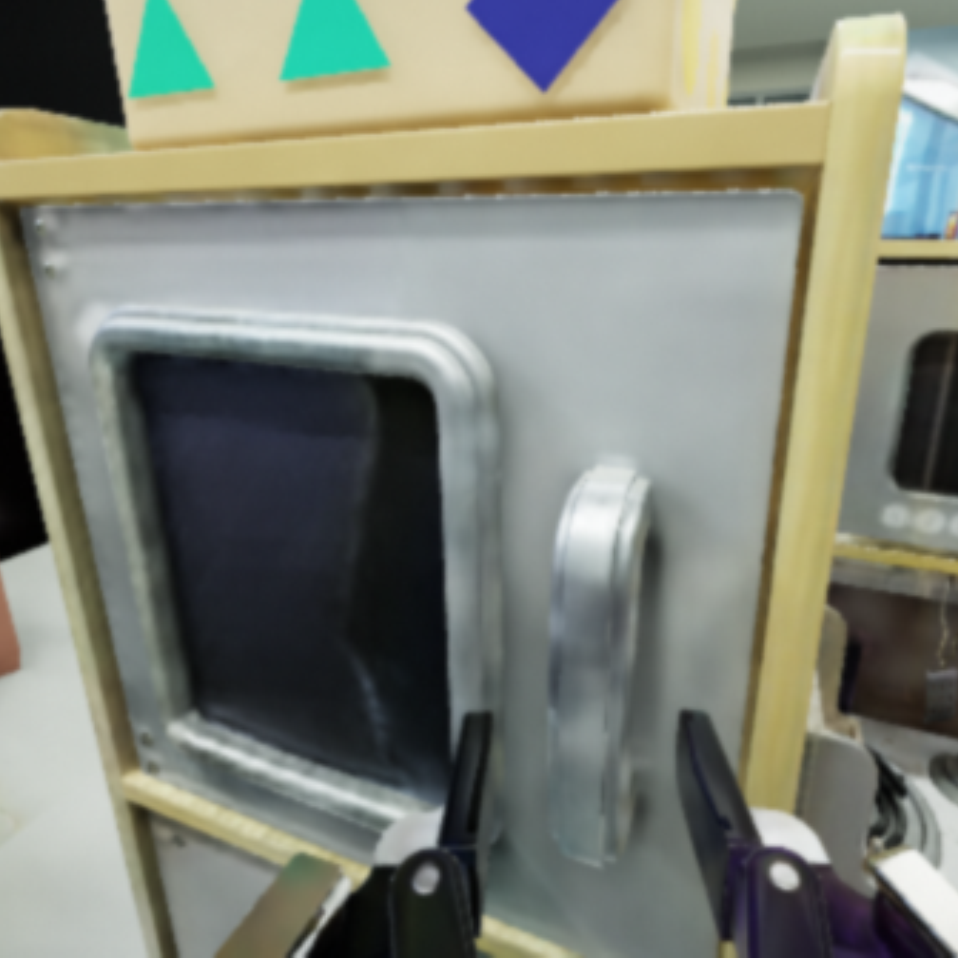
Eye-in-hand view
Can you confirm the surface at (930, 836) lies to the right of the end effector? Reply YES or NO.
YES
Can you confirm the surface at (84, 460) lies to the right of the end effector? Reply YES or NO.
NO
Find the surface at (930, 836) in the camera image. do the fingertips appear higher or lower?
higher
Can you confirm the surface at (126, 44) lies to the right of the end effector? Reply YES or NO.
NO
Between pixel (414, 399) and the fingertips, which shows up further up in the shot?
pixel (414, 399)
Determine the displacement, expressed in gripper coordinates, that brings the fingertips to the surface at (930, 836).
26.8 cm right; 27.7 cm down; 22.3 cm forward
